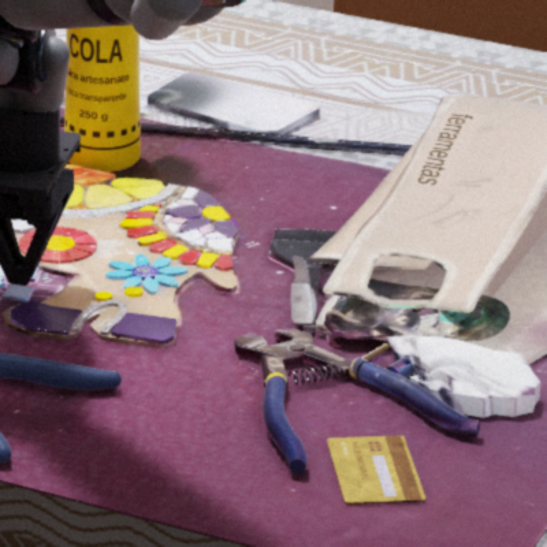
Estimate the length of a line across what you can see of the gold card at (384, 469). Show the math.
Physical size ~ 5.5 cm
Edges: (335, 471), (415, 468)
Apparent size = sqrt((415 - 335)**2 + (471 - 468)**2) = 80 px
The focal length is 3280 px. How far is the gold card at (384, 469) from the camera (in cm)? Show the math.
Depth = focal length * physical size / apparent size = 3280 * 5.5 / 80 = 225.5 cm
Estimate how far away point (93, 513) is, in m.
2.182
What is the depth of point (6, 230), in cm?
242.1
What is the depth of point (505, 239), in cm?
240.2
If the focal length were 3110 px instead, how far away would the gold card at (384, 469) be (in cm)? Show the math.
Depth = focal length * physical size / apparent size = 3110 * 5.5 / 80 = 213.8 cm
